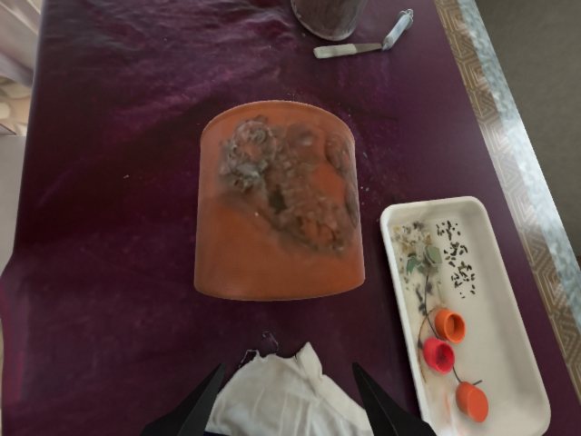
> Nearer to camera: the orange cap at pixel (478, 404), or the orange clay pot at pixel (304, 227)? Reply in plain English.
For the orange cap at pixel (478, 404) versus the orange clay pot at pixel (304, 227), closer to the camera is the orange clay pot.
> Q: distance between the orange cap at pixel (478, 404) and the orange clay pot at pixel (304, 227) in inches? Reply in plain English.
Measured point to point, the orange cap at pixel (478, 404) and the orange clay pot at pixel (304, 227) are 12.4 inches apart.
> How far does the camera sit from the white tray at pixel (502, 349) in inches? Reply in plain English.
Looking through the camera, the white tray at pixel (502, 349) is about 9.1 inches away.
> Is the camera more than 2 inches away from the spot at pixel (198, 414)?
yes
